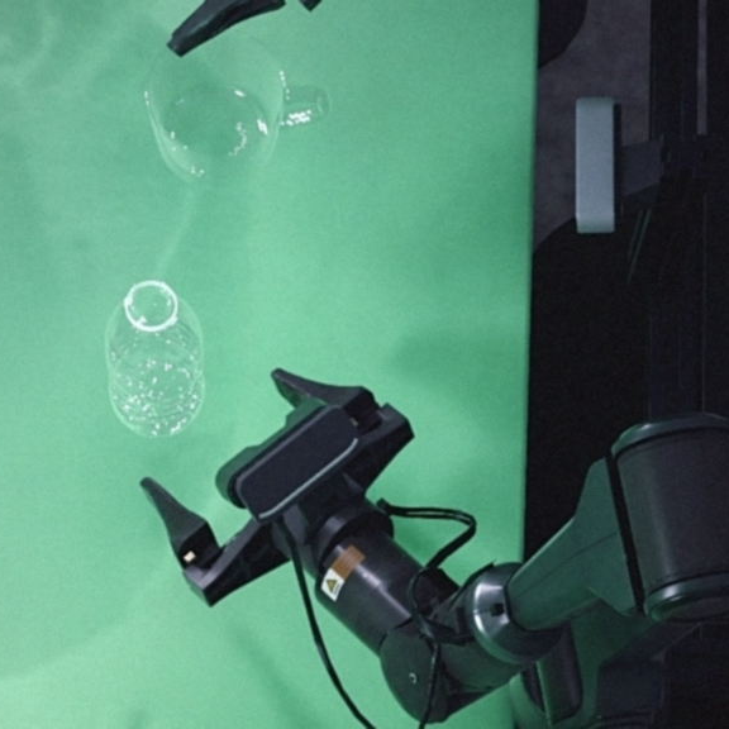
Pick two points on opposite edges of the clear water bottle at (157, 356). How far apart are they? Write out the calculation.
Physical size ≈ 5.9 cm
Opposite edges: (106, 360), (203, 353)
Size in pixels = sqrt((203 - 106)^2 + (360 - 353)^2) = 97 px
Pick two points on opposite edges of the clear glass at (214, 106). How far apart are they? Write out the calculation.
Physical size ≈ 9.8 cm
Opposite edges: (159, 151), (276, 57)
Size in pixels = sqrt((276 - 159)^2 + (151 - 57)^2) = 150 px
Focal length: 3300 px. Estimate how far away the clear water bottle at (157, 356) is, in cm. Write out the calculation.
Distance = focal length * physical size / size in pixels = 3300 * 5.9 / 97 = 200.7 cm
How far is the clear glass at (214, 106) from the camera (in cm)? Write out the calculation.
Distance = focal length * physical size / size in pixels = 3300 * 9.8 / 150 = 215.6 cm
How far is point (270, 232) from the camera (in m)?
2.151
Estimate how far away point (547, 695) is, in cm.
193.1
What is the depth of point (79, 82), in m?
2.187
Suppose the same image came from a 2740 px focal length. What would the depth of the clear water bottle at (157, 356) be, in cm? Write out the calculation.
Distance = focal length * physical size / size in pixels = 2740 * 5.9 / 97 = 166.7 cm
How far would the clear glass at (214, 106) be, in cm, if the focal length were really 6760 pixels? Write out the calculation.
Distance = focal length * physical size / size in pixels = 6760 * 9.8 / 150 = 441.7 cm
